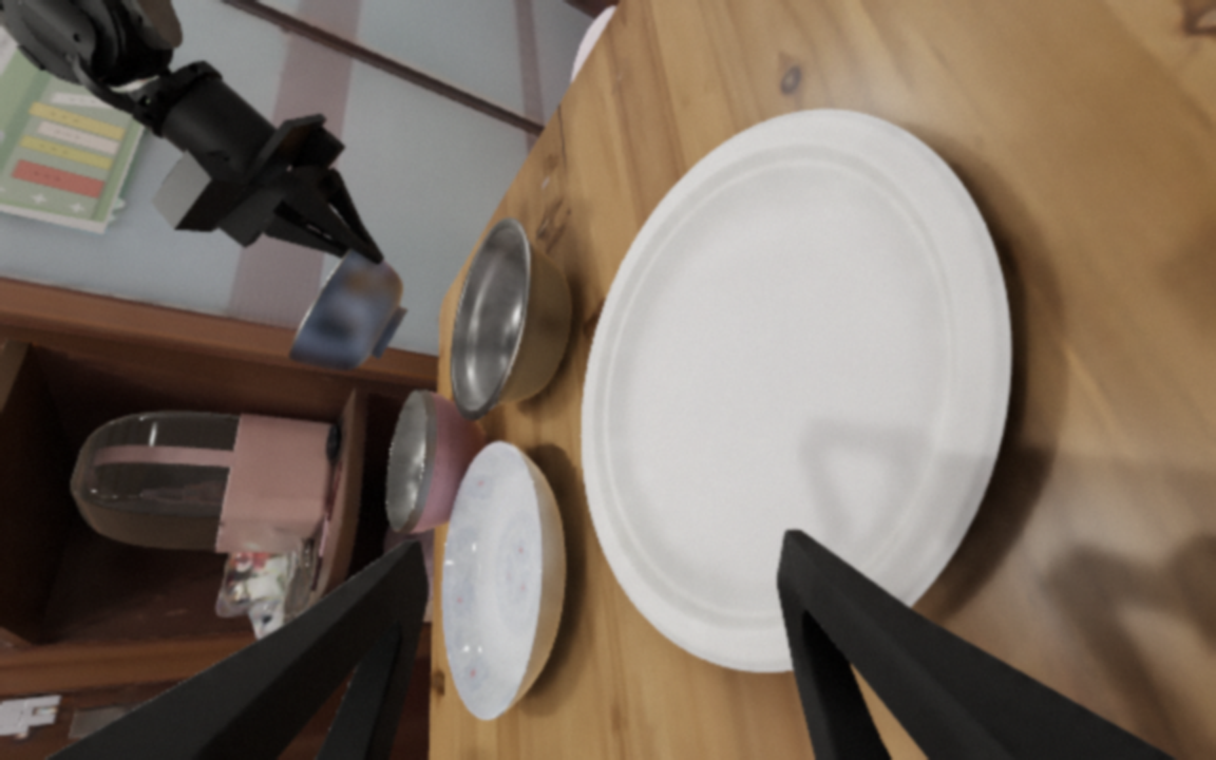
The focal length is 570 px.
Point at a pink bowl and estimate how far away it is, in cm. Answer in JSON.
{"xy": [428, 453], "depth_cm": 45.3}
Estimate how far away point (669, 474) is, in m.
0.298
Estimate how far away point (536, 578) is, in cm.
38.7
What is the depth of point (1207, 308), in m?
0.138
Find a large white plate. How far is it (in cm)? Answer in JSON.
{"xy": [783, 399], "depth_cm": 24.2}
